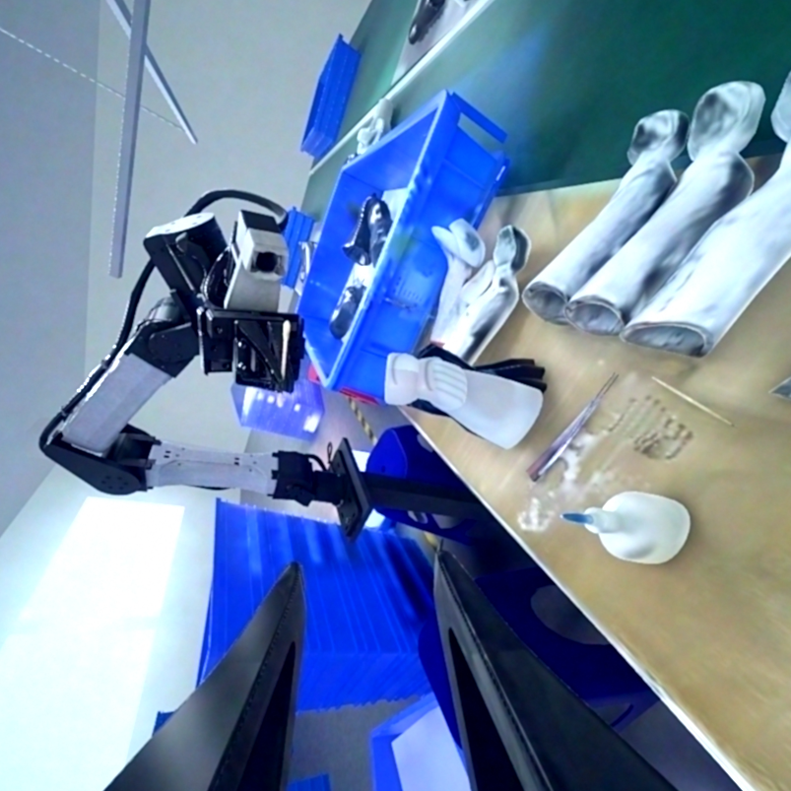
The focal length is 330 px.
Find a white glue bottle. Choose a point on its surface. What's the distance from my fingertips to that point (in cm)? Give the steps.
Where the fingertips would meet: pixel (369, 571), depth ≈ 10.0 cm
White glue bottle: pixel (656, 535), depth ≈ 20.3 cm
Forward = object depth - fingertip depth = 20.3 - 10.0 = 10.3 cm
Right of the fingertips ≈ 17.4 cm
Down from the fingertips ≈ 1.8 cm
Total distance = sqrt(forward^2 + right^2 + down^2) = sqrt(10.3^2 + 17.4^2 + 1.8^2) = 20.3 cm
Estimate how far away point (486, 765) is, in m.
0.073
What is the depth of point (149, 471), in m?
0.508
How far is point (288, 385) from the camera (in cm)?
29.3
